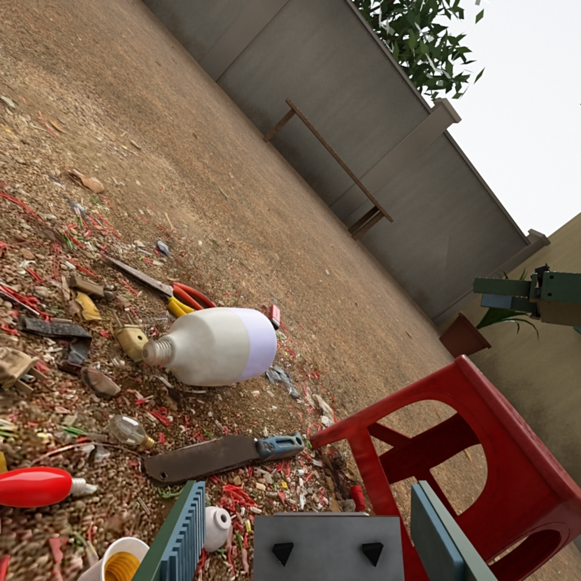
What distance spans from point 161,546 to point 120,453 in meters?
0.25

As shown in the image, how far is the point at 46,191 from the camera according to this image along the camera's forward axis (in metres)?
0.54

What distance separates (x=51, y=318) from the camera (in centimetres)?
39.8

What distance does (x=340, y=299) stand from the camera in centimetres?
158.4

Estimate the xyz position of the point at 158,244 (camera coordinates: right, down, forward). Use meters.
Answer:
(-0.216, -0.074, 0.678)

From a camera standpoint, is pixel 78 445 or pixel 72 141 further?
pixel 72 141

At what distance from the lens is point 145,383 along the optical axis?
438 millimetres

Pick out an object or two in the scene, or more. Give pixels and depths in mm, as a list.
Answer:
- knife [213, 457]: 430 mm
- brown plug [17, 360]: 324 mm
- large white light bulb [195, 352]: 447 mm
- red plastic stool [509, 505]: 435 mm
- small clear glass bulb [129, 433]: 357 mm
- red candle bulb [24, 484]: 257 mm

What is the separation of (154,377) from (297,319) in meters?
0.56

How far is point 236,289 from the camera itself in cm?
81.9

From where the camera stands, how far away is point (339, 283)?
1821 millimetres

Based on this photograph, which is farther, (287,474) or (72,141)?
(72,141)

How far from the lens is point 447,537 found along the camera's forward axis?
0.14 meters

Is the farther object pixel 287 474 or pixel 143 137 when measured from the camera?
pixel 143 137

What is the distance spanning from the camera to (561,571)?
1361 millimetres

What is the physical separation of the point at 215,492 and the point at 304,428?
0.25 m

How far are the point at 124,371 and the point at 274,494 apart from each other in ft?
0.72

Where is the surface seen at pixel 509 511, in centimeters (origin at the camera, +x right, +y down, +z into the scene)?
(22.9, 23.1, 43.3)
